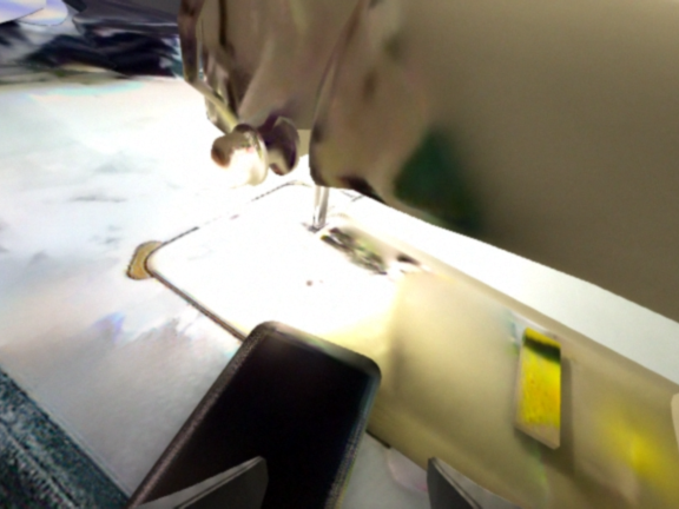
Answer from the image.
**Question:** Who's closer to the camera, the small yellow block @ (533,409) or the spot at (410,297)?
(A) the small yellow block @ (533,409)
(B) the spot at (410,297)
**Answer:** (A)

**Question:** need distance the small yellow block @ (533,409) to the sewing machine tension knob @ (244,167)
(A) 5.0 inches
(B) 8.9 inches
(C) 15.8 inches
**Answer:** (B)

**Question:** Which is further off, the sewing machine tension knob @ (244,167) or the spot at (644,212)?
(A) the spot at (644,212)
(B) the sewing machine tension knob @ (244,167)
**Answer:** (B)

**Question:** depth of the spot at (333,8)
(A) 4.9 inches
(B) 2.3 inches
**Answer:** (A)

